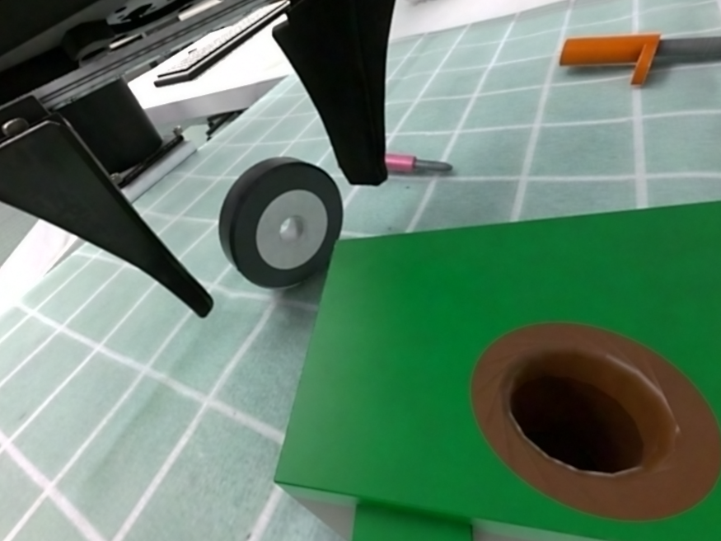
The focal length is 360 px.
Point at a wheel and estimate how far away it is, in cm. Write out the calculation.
Position in the image: (295, 195)
Opposite edges: (250, 282), (309, 163)
Size in the image = √((309 − 250)² + (282 − 163)²) = 133 px
Physical size ≈ 4.9 cm
Depth = focal length × physical size / size in the image = 360 × 4.9 / 133 = 13.3 cm
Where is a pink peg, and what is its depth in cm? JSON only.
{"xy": [394, 162], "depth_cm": 18.7}
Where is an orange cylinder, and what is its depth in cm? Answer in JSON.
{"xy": [622, 49], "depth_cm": 18.9}
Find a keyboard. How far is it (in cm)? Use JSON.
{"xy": [221, 46], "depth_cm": 69.7}
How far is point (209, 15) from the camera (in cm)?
10.5
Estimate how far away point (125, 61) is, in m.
0.099
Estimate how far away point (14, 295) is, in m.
0.330
